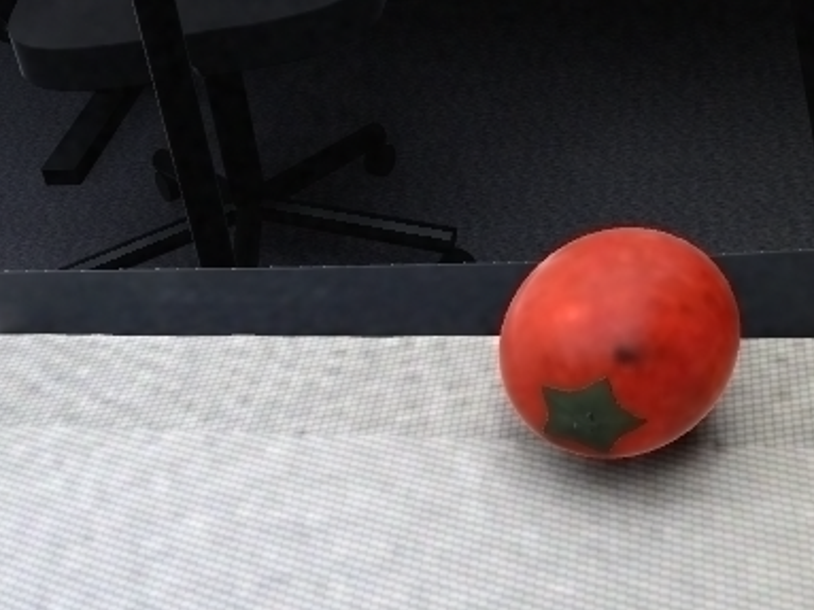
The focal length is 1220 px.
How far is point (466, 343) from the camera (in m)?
0.337
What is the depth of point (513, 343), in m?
0.276
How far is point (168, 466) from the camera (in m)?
0.320
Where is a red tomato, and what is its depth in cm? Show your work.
Pixel: (589, 343)
Edge pixels: (499, 342), (739, 342)
Size in the image = 739 − 499 = 240 px
True size ≈ 5.2 cm
Distance from the camera = focal length × true size ÷ size in the image = 1220 × 5.2 ÷ 240 = 26.4 cm
